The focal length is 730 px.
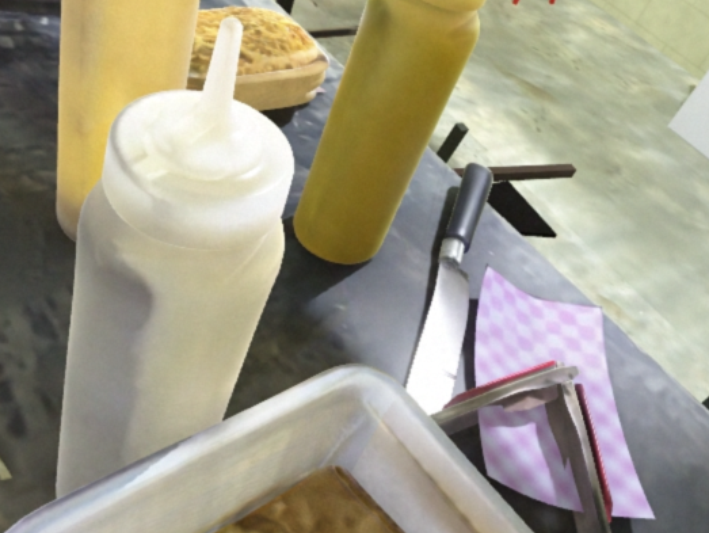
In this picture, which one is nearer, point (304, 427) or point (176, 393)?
point (176, 393)

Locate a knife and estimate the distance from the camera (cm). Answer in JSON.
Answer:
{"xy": [445, 343], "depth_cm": 46.7}

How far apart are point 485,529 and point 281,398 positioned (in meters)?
0.095

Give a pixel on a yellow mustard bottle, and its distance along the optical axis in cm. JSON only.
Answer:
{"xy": [380, 68], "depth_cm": 40.0}

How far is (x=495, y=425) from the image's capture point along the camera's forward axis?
0.430 m

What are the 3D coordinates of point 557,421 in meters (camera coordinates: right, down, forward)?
(0.127, 0.097, 0.455)

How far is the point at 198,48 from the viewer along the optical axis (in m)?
0.532

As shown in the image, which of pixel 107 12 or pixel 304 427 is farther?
pixel 107 12

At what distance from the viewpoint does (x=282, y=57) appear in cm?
56.6

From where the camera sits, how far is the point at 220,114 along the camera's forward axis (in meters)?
0.197

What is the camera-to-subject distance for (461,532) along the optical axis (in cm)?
28.8

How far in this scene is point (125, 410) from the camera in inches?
9.47

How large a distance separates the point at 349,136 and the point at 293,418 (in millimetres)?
198

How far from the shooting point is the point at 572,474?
428 millimetres

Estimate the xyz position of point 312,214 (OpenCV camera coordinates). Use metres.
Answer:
(-0.028, -0.034, 0.476)

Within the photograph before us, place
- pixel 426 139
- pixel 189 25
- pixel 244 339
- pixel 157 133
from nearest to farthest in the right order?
pixel 157 133, pixel 244 339, pixel 189 25, pixel 426 139

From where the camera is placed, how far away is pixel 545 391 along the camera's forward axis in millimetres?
467

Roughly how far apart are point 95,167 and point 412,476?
23.5 cm

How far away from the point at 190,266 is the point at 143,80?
7.66 inches
